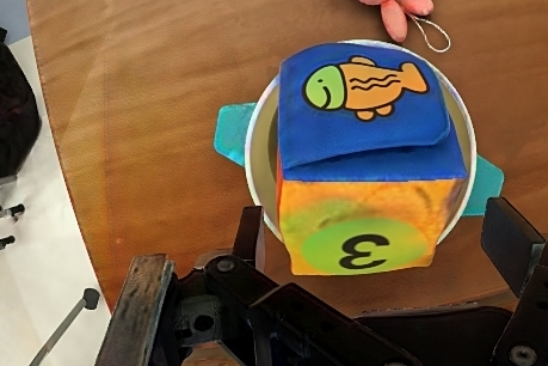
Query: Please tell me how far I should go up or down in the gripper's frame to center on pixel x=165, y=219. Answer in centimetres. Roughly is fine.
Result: 7 cm down
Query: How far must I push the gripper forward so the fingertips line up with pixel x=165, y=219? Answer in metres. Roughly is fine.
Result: 0.11 m
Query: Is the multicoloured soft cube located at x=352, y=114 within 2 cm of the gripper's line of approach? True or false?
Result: False
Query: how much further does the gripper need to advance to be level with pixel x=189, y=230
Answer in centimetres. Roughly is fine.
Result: 11 cm
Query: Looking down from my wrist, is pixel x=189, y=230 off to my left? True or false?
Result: True
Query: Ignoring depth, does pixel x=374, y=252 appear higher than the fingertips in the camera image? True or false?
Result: False
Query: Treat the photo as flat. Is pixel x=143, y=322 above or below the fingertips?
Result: Below
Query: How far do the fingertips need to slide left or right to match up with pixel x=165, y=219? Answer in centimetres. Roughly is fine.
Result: 13 cm to the left
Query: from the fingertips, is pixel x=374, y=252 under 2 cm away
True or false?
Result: False
